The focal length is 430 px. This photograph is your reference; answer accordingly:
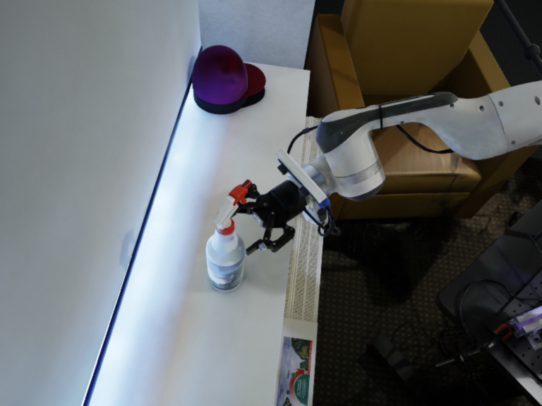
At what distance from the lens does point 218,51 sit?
1.227 meters

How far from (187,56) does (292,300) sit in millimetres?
763

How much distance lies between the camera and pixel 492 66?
5.882 ft

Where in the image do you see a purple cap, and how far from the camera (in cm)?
(224, 84), 123.3 cm

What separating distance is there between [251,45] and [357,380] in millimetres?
1310

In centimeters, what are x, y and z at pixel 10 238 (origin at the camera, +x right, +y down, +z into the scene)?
(-31.6, 4.3, 51.6)

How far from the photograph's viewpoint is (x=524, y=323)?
1.022m

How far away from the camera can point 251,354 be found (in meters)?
0.932

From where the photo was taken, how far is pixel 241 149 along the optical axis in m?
1.245

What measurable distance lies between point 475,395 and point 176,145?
1.168m

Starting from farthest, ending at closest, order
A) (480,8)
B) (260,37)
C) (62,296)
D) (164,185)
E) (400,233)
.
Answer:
(400,233) > (480,8) > (260,37) > (164,185) > (62,296)

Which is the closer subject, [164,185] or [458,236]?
[164,185]

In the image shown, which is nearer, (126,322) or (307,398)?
(126,322)

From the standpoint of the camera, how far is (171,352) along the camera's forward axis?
922 mm

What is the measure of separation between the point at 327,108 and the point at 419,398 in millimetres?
1151

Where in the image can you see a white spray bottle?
(219, 275)

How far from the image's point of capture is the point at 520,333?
3.365ft

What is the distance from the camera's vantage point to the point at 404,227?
6.797ft

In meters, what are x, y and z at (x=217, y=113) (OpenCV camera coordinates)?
(-0.166, -0.277, 1.311)
